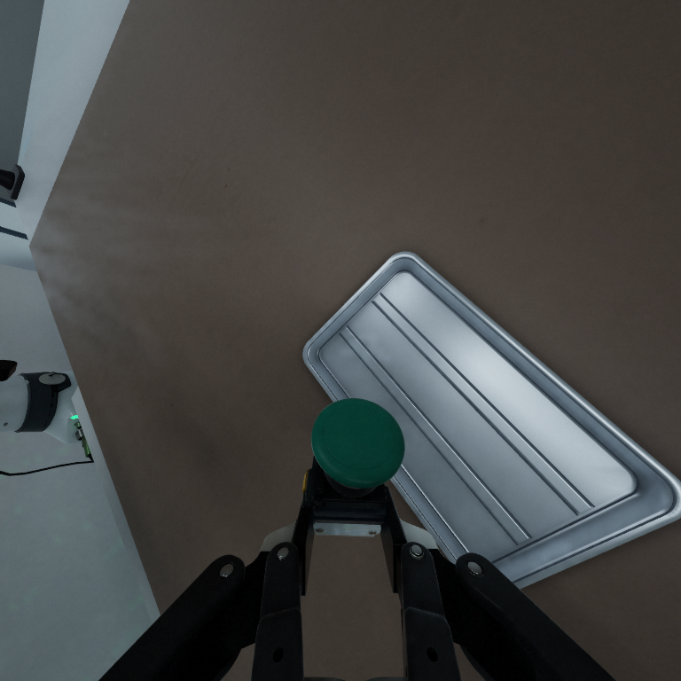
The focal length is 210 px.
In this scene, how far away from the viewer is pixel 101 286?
404 millimetres

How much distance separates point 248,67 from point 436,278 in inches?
15.66

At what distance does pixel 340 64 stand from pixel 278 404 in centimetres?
38.3

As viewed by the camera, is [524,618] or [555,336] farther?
[555,336]

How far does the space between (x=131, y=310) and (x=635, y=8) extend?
24.64 inches

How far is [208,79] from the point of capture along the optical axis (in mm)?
318

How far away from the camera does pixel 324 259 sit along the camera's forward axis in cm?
22.5

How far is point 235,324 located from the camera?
0.879 ft

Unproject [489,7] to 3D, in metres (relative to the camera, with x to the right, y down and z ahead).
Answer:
(0.127, -0.284, 0.180)

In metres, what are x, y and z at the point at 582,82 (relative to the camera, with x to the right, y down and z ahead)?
(0.176, -0.188, 0.154)

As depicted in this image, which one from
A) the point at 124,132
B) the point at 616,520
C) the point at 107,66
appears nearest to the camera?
the point at 616,520

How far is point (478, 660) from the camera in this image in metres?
0.068

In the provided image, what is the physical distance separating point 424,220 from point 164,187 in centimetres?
42.0

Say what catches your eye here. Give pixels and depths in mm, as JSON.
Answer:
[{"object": "green button", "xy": [349, 495], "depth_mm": 91}]

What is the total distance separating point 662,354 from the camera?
0.430ft

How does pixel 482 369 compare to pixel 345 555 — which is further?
pixel 345 555

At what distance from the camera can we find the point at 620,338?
139 mm

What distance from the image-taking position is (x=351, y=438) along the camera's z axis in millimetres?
86
